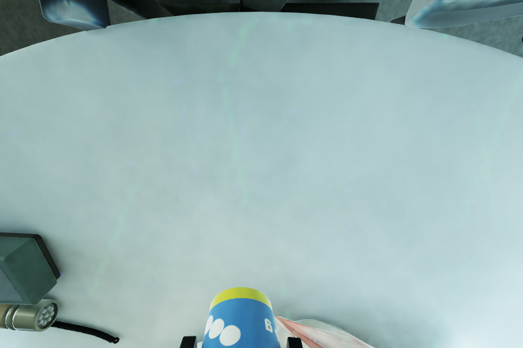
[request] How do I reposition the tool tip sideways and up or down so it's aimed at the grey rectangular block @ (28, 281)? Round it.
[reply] left 6 inches, then up 0 inches
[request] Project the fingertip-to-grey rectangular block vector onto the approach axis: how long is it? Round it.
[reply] 2 inches
